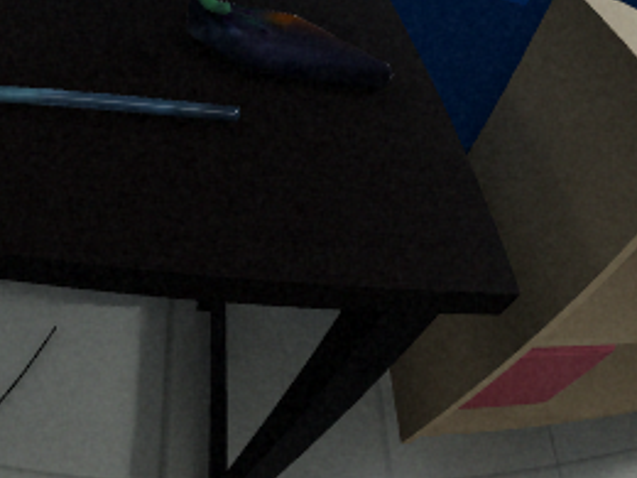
<question>nearer the camera? the spot at (547, 420) or the spot at (138, 99)
Answer in a sentence.</question>
<answer>The spot at (138, 99) sits closer.</answer>
<question>How far does the spot at (403, 99) lie from the point of view of this shot, in cm? No need to be exact. Tell me briefly.</question>
<answer>Close to 32 centimeters.</answer>
<question>Assess if the spot at (616, 449) is at a larger distance from the camera than the spot at (398, 165).</question>
<answer>Yep</answer>
